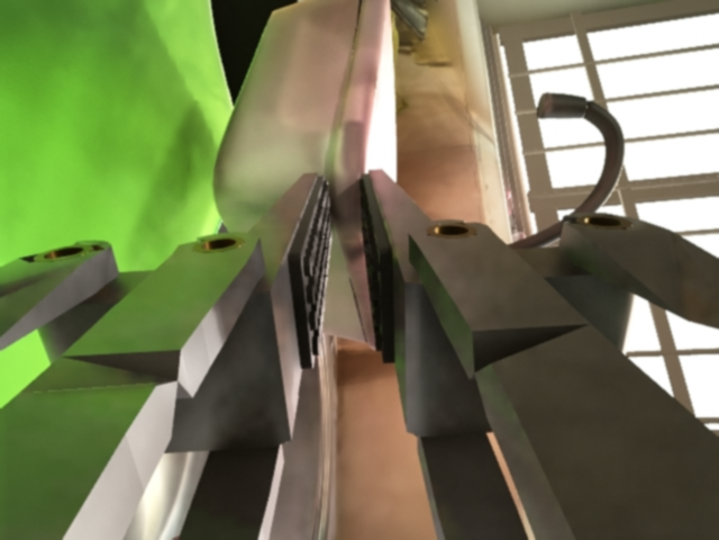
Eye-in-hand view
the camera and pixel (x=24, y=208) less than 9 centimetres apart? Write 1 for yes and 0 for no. 0
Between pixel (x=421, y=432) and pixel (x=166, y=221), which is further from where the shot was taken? Pixel (x=166, y=221)
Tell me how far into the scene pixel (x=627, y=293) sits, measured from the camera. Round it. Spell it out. Five centimetres
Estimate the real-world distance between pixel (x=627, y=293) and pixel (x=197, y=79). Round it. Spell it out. Twenty-seven centimetres
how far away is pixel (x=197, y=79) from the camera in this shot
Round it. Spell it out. Twenty-five centimetres
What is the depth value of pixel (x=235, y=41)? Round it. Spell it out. Thirty-three centimetres
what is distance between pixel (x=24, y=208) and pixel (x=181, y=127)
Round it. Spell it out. Eleven centimetres
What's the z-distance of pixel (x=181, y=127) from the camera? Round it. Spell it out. Twenty-three centimetres
